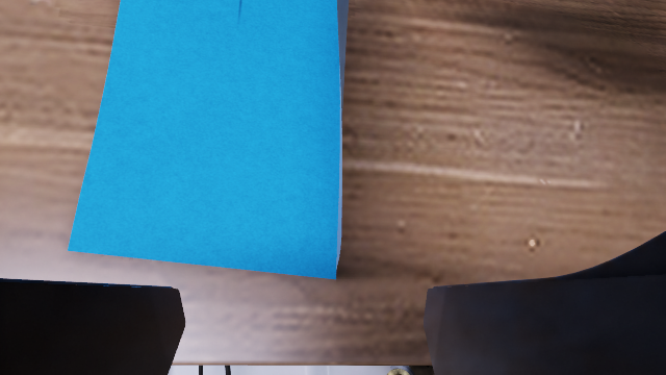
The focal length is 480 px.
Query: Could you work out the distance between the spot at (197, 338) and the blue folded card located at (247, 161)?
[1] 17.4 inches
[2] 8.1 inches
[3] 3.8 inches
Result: 3
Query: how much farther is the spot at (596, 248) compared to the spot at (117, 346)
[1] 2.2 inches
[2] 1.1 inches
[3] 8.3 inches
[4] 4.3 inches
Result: 3
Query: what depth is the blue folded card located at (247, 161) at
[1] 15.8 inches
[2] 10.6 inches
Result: 2
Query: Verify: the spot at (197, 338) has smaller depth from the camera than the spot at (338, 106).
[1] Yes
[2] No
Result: 1
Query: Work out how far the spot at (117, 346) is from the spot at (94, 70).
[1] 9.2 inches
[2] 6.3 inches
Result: 1
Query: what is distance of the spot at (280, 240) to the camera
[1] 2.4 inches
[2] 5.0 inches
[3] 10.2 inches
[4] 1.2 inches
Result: 3
